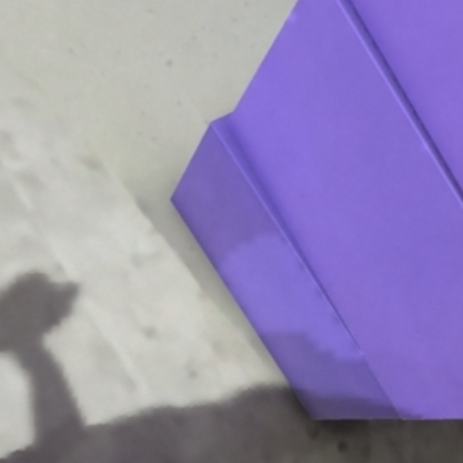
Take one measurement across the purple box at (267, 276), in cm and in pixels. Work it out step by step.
Real size: about 13.9 cm
Edges: (196, 148), (346, 418)
Apparent size = sqrt((346 - 196)^2 + (418 - 148)^2) = 309 px
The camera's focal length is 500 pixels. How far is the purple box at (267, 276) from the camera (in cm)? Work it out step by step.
Depth = focal length * real size / apparent size = 500 * 13.9 / 309 = 22.5 cm
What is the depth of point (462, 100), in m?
0.117
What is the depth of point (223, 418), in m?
0.248
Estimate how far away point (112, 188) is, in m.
0.257
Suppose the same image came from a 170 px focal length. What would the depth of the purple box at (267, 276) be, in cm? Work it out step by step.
Depth = focal length * real size / apparent size = 170 * 13.9 / 309 = 7.6 cm
